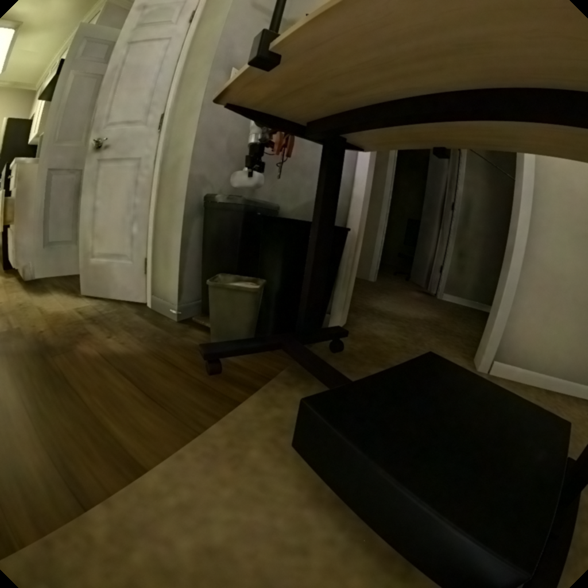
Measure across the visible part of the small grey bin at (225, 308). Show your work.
True span: about 21.1 cm
Edge pixels: (209, 308), (260, 304)
Span in the image = sqrt((260 - 209)^2 + (308 - 304)^2) = 51 px
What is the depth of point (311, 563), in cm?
33.2
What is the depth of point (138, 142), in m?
1.160
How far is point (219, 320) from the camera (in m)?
1.068
